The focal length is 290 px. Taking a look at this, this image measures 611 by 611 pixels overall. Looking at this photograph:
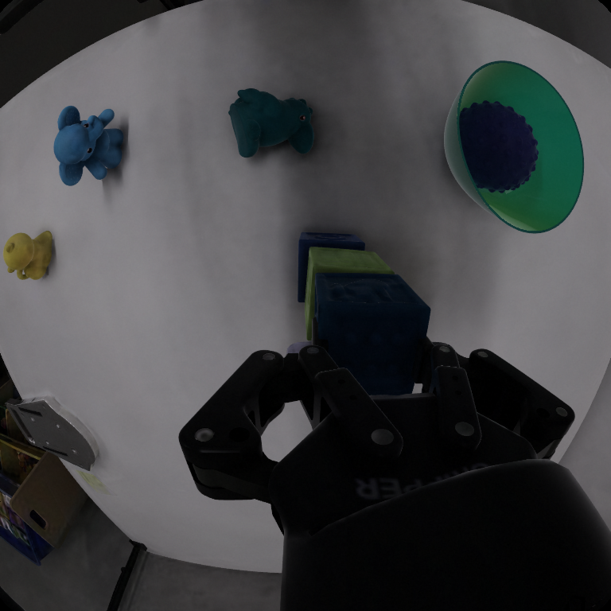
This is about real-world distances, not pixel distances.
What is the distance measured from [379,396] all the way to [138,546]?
103.4 centimetres

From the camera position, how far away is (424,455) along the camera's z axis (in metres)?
0.069

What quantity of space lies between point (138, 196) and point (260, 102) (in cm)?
16.7

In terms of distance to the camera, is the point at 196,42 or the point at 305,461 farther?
the point at 196,42

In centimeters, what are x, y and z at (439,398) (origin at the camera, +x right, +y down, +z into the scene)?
(4.4, 3.1, 8.6)

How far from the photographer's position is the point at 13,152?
225 mm

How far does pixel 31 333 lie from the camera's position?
0.329 m

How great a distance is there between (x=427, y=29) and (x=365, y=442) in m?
0.370

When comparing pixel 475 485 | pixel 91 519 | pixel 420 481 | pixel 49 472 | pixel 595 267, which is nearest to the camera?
pixel 475 485

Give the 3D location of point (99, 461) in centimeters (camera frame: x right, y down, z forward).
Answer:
(-42.0, 31.8, 43.2)

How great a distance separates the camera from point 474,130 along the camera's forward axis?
176 millimetres

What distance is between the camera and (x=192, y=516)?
484mm

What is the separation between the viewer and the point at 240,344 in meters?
0.323

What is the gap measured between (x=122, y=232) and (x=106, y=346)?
0.528 feet

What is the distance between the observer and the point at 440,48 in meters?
0.200

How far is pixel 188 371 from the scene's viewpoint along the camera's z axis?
1.110 ft

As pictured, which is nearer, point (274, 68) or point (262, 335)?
point (274, 68)
